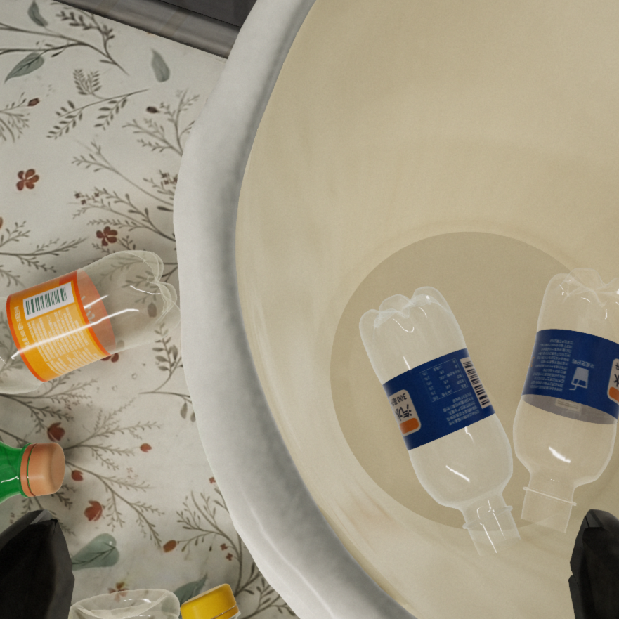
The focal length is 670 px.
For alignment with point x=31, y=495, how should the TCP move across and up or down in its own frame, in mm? It's 184 millimetres left and 222 millimetres down.
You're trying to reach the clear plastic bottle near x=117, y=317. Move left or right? From what I can see, left.
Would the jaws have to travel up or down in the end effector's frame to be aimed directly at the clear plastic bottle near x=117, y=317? You'd move down.
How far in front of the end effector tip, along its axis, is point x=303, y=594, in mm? Around 19 millimetres forward.
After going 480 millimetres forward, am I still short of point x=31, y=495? nope
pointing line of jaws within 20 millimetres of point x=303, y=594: nope
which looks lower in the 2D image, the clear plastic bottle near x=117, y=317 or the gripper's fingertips In the 2D image, the gripper's fingertips appear lower than the clear plastic bottle near x=117, y=317.
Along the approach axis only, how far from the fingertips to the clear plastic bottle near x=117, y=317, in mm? Approx. 262 millimetres.
